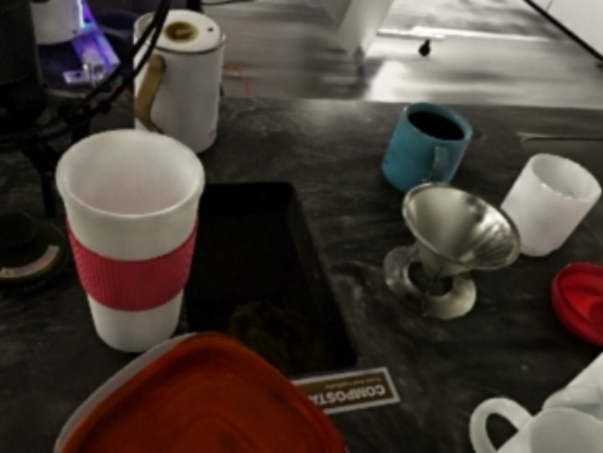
Query: Which one is more in the foreground, the blue mug @ (446,133) or the spot at (552,417)?
Result: spot at (552,417)
Query: Which one is more in the foreground, the spot at (237,240) or the steel coffee filter cone @ (450,233)?
Result: steel coffee filter cone @ (450,233)
Query: Which one is more in the foreground, the white cup @ (96,179) or the white mug @ (544,192)?
Result: white cup
Query: Which one is more in the foreground, the spot at (398,222) or the spot at (96,250)?
Result: spot at (96,250)
Query: Which one is more in the foreground, the spot at (0,174) or the spot at (85,295)?
Result: spot at (85,295)
Query: depth of the spot at (314,250)
I need it in inches. Leave out the unit.
Result: 21.6
Query: Estimate how far the steel coffee filter cone @ (450,233) lies from the blue mug @ (446,133) in the physical scene. I need it in inches. Leave out the unit.
Result: 6.5
